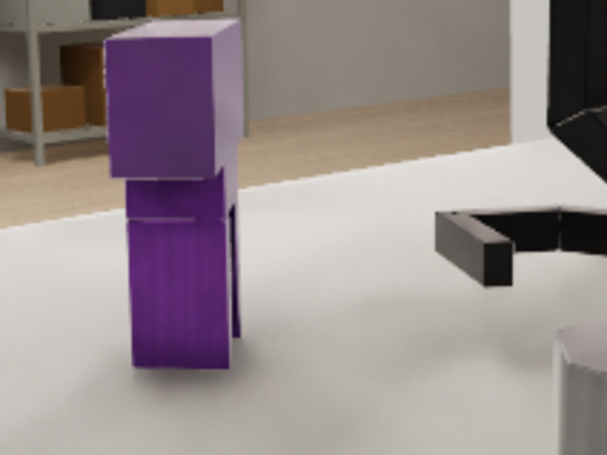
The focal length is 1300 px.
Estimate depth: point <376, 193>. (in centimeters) 29.2 cm
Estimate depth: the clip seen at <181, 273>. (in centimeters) 16.8 cm
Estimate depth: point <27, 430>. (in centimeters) 15.0 cm
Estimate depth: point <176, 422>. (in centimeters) 15.3 cm
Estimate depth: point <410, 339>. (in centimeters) 18.5 cm
